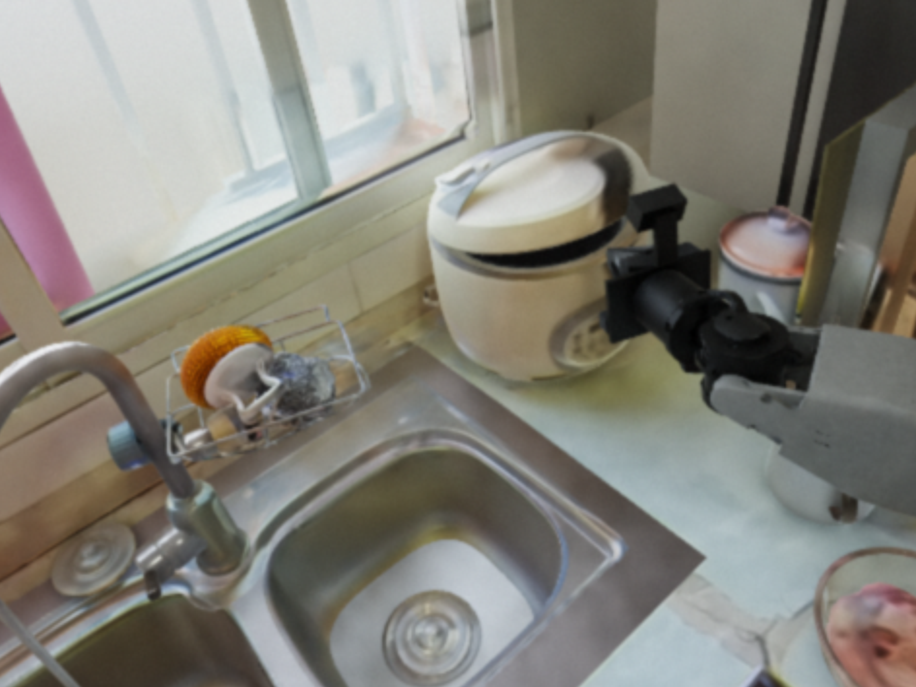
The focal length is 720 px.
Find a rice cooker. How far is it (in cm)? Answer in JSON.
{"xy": [565, 307], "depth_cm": 79.2}
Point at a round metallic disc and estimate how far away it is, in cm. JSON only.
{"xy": [107, 544], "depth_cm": 77.8}
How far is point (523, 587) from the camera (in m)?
0.858
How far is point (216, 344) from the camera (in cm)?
62.7
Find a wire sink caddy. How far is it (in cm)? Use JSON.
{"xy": [171, 429], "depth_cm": 65.1}
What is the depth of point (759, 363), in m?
0.513
